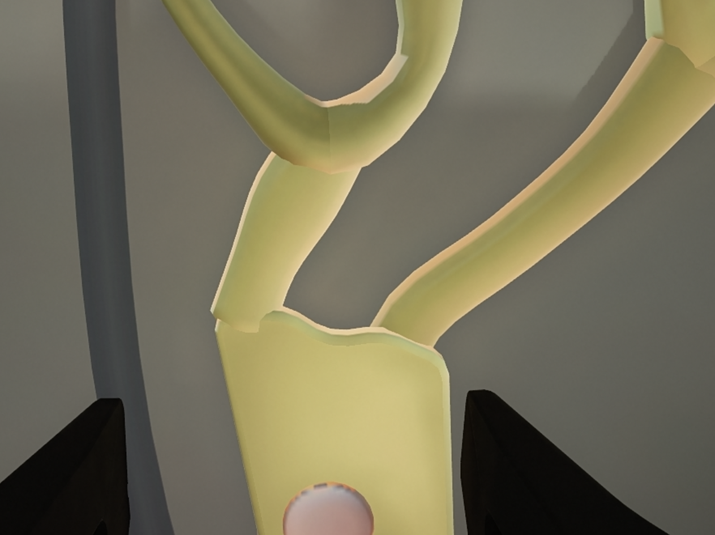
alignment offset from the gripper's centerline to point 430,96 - right by 15 mm; up by 42 mm
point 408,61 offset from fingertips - right by 12 mm; up by 46 mm; forward by 8 mm
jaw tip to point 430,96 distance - 45 mm
